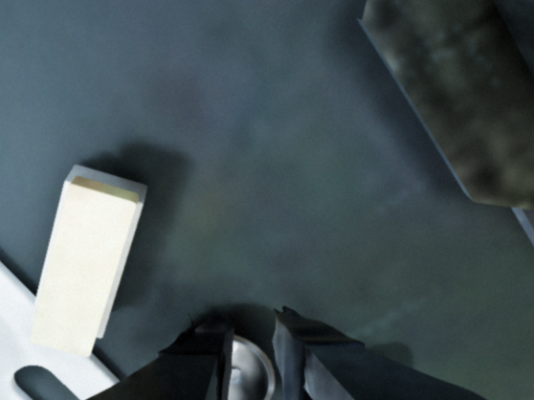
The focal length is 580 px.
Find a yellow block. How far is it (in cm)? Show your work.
Location: (84, 225)
Edges: (57, 349), (109, 174)
Span in the image = √((109 − 57)² + (349 − 174)²) = 183 px
Actual span ≈ 7.8 cm
Depth = focal length × actual span ÷ span in the image = 580 × 7.8 ÷ 183 = 24.7 cm
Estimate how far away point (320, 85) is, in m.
0.241
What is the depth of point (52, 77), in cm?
23.8
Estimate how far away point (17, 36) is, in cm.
23.1
